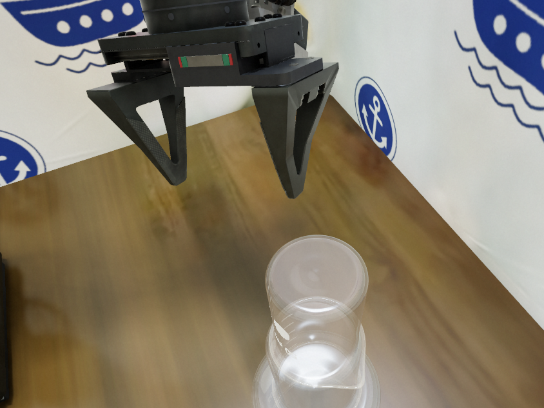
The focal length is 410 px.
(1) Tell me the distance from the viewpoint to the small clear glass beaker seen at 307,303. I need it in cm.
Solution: 15.1 cm.
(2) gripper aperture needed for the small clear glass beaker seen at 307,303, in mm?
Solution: 37 mm.
